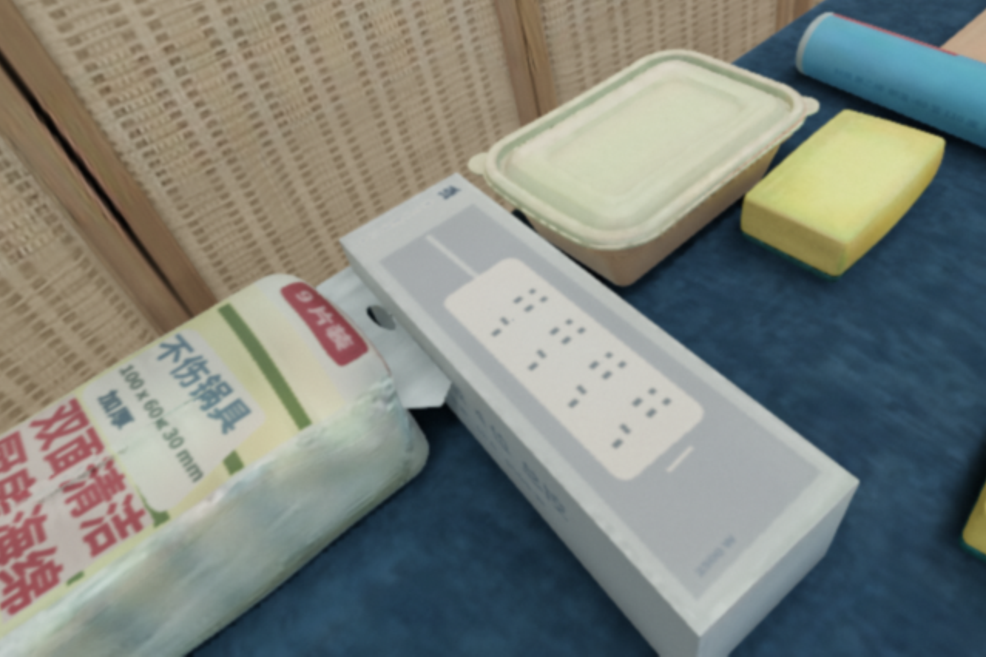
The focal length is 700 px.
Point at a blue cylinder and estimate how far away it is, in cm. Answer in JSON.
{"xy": [886, 67], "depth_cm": 46.8}
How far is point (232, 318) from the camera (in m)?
0.324
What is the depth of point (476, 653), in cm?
27.5
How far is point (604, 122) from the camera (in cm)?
42.6
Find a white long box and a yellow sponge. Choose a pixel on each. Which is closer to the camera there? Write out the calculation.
White long box: pixel (597, 383), depth ≈ 27.9 cm
Yellow sponge: pixel (854, 201), depth ≈ 37.7 cm
Comparison: 27.9 < 37.7
Closer to the camera: white long box
